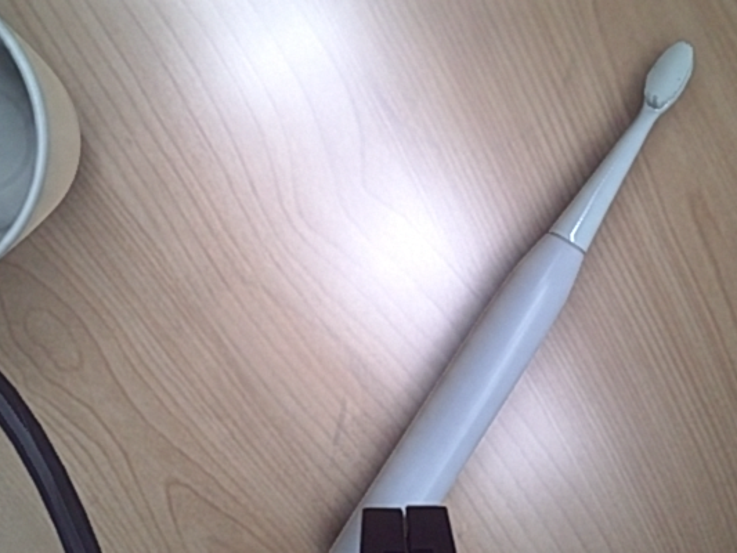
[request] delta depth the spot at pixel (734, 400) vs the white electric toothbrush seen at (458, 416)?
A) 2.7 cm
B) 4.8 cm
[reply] B
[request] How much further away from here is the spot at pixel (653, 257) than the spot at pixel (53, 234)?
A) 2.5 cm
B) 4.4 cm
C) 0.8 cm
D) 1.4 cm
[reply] B
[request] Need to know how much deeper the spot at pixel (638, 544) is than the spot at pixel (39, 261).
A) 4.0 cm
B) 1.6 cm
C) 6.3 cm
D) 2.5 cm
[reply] C
